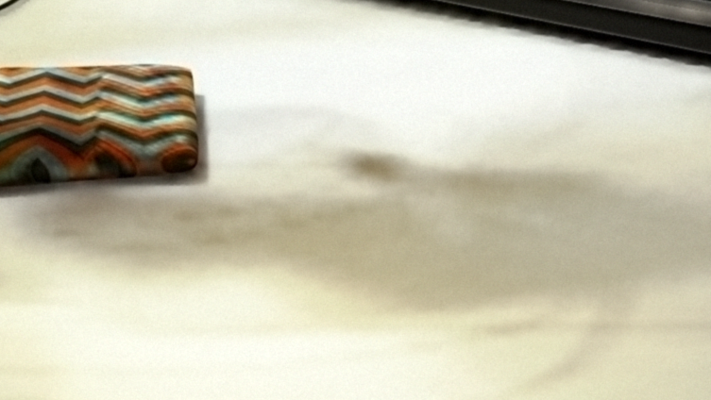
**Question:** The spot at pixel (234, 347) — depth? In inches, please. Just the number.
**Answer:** 40

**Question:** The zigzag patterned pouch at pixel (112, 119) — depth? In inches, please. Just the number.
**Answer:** 46

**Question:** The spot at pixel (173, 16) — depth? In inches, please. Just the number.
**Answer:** 53

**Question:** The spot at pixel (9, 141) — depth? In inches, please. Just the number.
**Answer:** 46

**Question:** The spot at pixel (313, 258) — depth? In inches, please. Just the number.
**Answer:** 42

